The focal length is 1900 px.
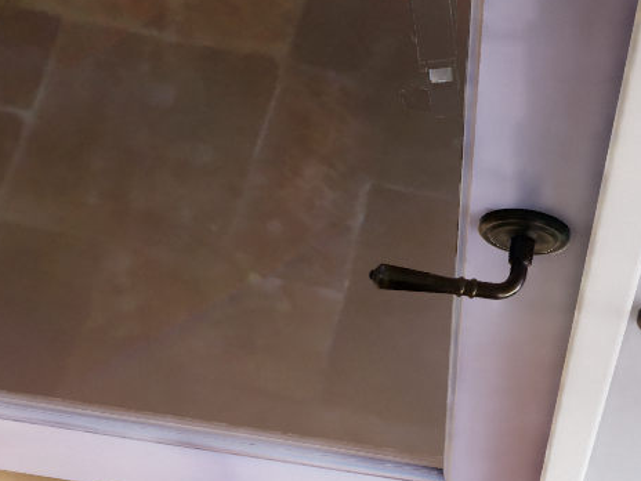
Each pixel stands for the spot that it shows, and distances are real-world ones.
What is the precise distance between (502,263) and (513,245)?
3.06 inches

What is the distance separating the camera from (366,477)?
2053mm

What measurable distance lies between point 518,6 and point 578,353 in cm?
40.7

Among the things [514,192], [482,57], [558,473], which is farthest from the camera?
[558,473]

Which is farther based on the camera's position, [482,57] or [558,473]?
[558,473]

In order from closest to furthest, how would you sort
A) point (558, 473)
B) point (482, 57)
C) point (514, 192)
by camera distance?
point (482, 57) → point (514, 192) → point (558, 473)

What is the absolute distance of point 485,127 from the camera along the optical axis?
127.1cm

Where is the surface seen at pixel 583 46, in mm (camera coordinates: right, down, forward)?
(160, -118, 1153)

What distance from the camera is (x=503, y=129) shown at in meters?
1.269

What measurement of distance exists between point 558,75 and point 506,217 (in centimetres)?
20.8

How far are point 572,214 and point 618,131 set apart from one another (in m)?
0.253

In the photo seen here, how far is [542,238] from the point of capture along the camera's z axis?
4.579 feet

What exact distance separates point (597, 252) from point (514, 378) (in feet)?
1.421

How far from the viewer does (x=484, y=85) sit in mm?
1218

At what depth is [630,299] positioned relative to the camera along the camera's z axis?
52.81 inches

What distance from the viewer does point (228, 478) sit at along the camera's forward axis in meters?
2.149

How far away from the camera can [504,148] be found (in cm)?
129.4

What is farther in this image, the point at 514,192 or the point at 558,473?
the point at 558,473

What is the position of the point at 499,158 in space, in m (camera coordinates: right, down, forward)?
(0.123, -0.057, 1.309)

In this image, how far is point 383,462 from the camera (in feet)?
6.695

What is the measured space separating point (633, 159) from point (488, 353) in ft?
1.727

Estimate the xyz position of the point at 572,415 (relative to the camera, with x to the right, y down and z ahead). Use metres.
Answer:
(0.209, 0.145, 1.582)
